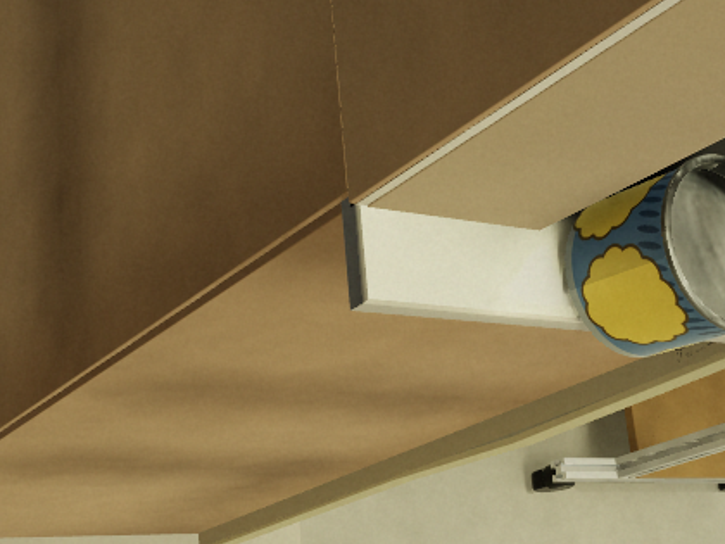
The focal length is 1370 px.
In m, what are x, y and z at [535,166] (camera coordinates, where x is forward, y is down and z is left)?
(0.436, -0.034, -0.056)

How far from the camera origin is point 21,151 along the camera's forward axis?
748 millimetres

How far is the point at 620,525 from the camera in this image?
54.22 inches

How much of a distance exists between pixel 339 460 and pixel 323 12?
465mm

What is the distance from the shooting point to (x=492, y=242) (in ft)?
1.591

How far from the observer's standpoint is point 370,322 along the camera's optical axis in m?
0.602

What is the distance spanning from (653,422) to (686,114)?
96.0 cm

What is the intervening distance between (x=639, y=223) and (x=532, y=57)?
0.353 feet

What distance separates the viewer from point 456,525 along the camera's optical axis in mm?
1272

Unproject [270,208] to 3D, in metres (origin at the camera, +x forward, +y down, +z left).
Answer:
(0.503, -0.023, 0.033)

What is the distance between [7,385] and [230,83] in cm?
26.1

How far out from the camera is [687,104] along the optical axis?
39.6 cm

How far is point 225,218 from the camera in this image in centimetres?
53.4

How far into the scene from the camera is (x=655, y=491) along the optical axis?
141.7 cm

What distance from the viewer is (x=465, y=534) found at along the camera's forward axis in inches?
50.15

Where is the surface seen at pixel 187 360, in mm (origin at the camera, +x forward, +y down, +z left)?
(635, 40, 78)

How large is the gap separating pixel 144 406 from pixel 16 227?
11.9 cm
